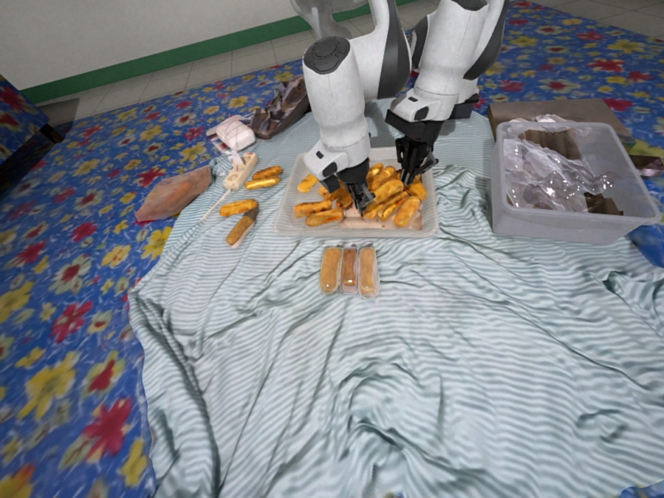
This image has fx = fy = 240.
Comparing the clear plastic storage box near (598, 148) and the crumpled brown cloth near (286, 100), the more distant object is the crumpled brown cloth.
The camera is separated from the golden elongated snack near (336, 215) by 70.4 centimeters.
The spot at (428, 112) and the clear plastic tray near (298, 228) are 43.8 centimeters apart.
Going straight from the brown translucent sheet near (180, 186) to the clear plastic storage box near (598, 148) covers 127.2 centimeters.
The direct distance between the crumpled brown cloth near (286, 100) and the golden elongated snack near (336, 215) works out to 62.9 centimeters.
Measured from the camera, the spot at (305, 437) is 43.1 centimeters away.
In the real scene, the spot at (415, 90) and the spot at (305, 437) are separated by 68.3 centimeters, point to point.
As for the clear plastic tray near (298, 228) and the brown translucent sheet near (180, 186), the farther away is the brown translucent sheet.
